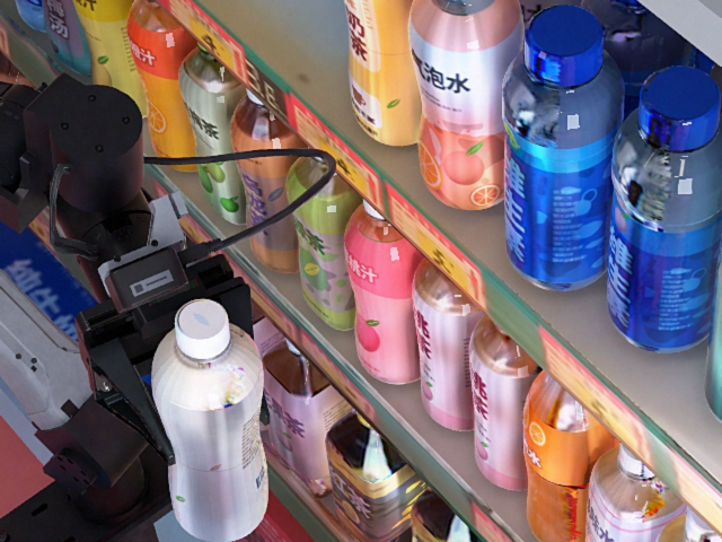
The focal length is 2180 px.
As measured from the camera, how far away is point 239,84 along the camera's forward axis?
5.415 ft

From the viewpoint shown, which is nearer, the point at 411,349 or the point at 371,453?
the point at 411,349

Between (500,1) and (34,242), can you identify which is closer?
(500,1)

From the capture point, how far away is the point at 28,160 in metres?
1.362

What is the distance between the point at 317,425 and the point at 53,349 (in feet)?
1.163

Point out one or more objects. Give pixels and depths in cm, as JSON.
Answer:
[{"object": "pale milk tea bottle", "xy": [207, 487], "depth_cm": 134.1}]

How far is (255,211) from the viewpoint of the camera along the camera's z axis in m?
1.694

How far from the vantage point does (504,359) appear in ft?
4.875

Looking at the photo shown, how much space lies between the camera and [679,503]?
56.59 inches

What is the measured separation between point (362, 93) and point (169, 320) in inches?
7.39

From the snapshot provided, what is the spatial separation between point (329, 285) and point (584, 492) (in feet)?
0.903

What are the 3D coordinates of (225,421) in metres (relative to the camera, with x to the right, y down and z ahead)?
(-0.079, 0.088, 1.273)

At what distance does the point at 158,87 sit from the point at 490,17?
0.545 meters

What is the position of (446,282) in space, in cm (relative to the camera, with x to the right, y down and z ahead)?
(5.9, 0.8, 151.8)

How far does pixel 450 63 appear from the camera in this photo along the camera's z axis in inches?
49.13

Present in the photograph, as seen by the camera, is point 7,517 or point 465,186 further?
point 7,517

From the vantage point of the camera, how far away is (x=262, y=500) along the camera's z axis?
138.2 cm

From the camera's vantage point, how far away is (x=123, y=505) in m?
1.762
